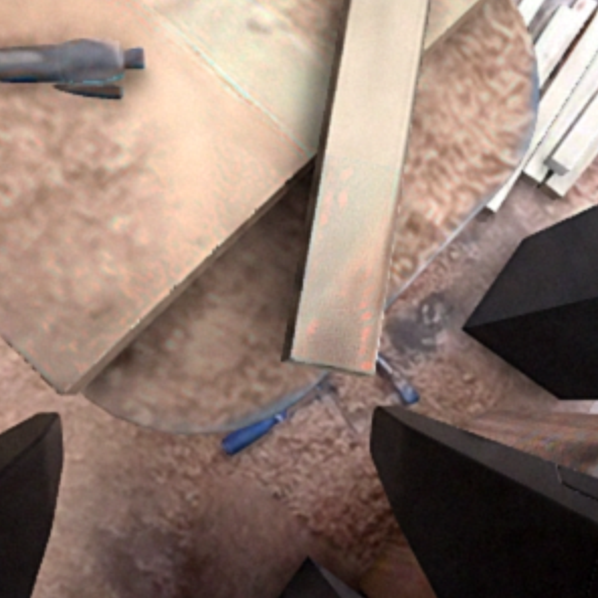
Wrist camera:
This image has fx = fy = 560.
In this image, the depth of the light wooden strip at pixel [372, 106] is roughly 7.9 inches.
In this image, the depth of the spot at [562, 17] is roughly 30.8 inches.
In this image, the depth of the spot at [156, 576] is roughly 23.3 inches.
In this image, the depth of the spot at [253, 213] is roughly 8.0 inches.
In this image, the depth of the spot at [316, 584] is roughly 22.0 inches.
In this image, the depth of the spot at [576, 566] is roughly 2.6 inches.
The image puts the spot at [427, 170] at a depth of 9.5 inches.
